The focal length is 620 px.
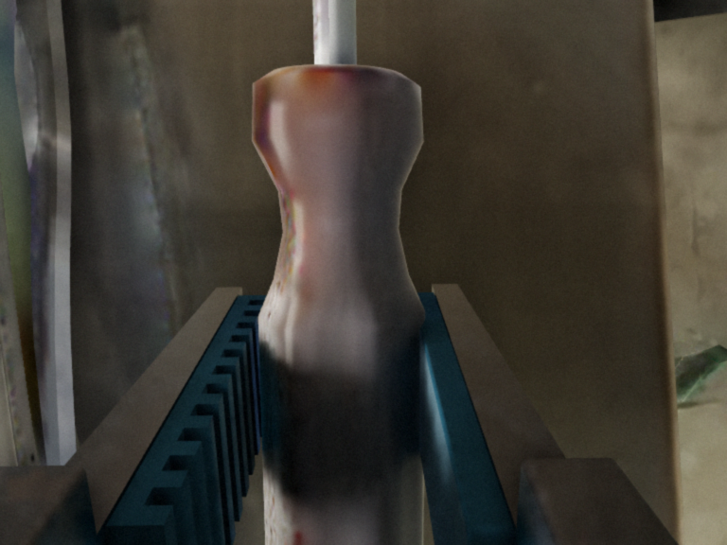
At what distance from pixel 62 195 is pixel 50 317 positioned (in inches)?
0.76

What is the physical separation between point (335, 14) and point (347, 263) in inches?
1.06

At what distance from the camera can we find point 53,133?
9.7cm

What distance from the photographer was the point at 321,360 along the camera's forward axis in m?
0.066

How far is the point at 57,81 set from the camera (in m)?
0.099

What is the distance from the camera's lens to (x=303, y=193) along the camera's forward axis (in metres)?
0.066

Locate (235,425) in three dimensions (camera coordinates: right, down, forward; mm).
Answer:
(-13, 16, 63)

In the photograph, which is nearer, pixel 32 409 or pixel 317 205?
pixel 317 205

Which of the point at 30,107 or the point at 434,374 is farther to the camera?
the point at 30,107

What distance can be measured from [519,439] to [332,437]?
0.025m

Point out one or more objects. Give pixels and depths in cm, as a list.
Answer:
- long screwdriver (325, 486): 6.8 cm

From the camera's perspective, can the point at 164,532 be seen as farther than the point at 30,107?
No

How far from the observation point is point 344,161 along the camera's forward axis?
0.207 feet

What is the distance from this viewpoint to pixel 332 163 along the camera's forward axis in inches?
2.49

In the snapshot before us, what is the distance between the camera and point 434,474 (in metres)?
0.059

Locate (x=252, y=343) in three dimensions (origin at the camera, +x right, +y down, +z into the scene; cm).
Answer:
(-1.3, 0.8, 7.3)

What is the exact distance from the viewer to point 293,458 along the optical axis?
6.8cm
